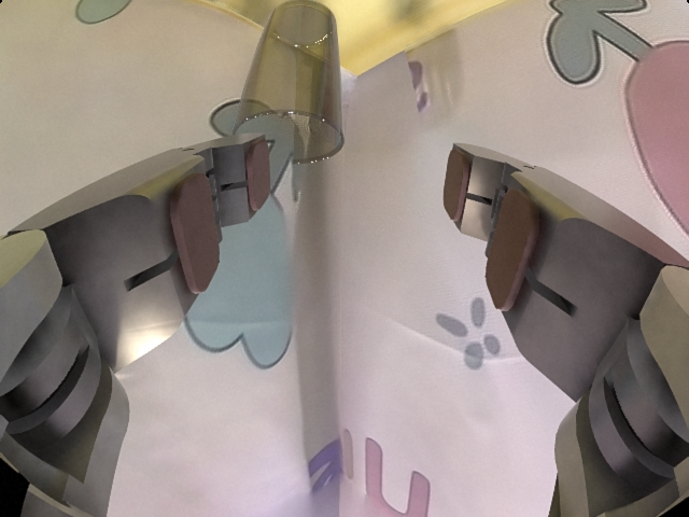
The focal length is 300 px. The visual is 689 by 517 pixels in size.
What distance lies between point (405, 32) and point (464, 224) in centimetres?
23.3

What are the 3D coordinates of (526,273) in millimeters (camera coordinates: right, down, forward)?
(43, 3, 61)

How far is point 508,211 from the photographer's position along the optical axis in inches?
2.66

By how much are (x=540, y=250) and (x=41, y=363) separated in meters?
0.089

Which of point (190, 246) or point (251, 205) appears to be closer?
point (190, 246)

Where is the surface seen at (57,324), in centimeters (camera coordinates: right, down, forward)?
(-4.3, 1.0, 2.9)

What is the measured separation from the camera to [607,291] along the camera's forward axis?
0.127 feet

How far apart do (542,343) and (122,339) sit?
9.2 centimetres

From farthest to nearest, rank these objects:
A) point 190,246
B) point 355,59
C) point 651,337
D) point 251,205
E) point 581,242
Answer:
point 355,59 → point 251,205 → point 190,246 → point 581,242 → point 651,337

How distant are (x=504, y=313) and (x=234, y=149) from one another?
0.107m

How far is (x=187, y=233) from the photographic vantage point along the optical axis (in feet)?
0.203

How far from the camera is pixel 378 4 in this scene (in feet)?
0.625

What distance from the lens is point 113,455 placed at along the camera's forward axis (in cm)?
3.2

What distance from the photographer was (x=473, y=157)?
101mm

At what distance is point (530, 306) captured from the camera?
0.056m

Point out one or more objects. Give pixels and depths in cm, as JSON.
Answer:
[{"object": "smoky grey cup", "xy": [307, 86], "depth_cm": 16.7}]

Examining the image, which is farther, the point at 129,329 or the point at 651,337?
the point at 129,329

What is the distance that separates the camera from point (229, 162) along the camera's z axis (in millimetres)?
104
